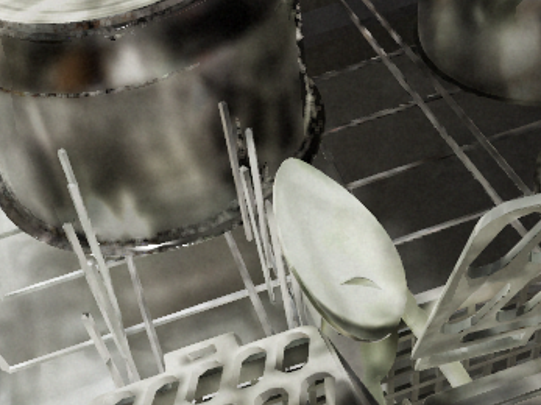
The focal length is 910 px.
[request] distance from the serving spoon located at <345, 239> to the surface at <325, 64>? Reply in plain English.
[reply] Measured point to point, the serving spoon located at <345, 239> and the surface at <325, 64> are 52.4 centimeters apart.
[request] The surface at <535, 402>: less than 15 centimeters from camera? Yes or no?
[reply] No
[request] Compare the serving spoon located at <345, 239> with the surface at <84, 377>: which one is closer to the camera? Reply in plain English.
[reply] Of the serving spoon located at <345, 239> and the surface at <84, 377>, the camera is closer to the serving spoon located at <345, 239>.
[request] What's the depth of the surface at <41, 16> in this frame? Reply in plain English.
[reply] From the lens, the surface at <41, 16> is about 48.8 centimeters away.
[request] Does the surface at <234, 17> lie beyond 60 centimeters of the camera? Yes or no?
[reply] No
